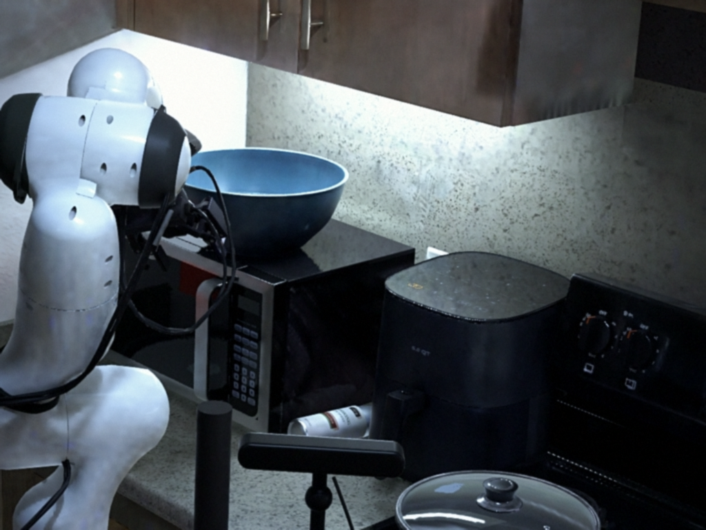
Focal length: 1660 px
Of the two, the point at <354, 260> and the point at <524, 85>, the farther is the point at <354, 260>.
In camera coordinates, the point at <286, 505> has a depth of 2.4 m.
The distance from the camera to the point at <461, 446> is 2.4 m.
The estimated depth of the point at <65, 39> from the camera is 2.7 m.
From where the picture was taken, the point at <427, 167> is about 2.8 m away.
